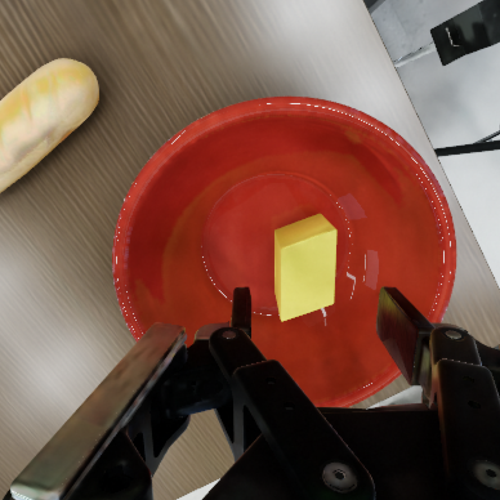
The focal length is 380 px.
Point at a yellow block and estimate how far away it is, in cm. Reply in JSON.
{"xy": [295, 251], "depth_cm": 18.6}
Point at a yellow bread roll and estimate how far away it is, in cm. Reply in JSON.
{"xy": [47, 112], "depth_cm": 18.9}
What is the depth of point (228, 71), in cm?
20.3
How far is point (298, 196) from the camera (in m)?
0.22
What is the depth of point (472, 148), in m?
0.64
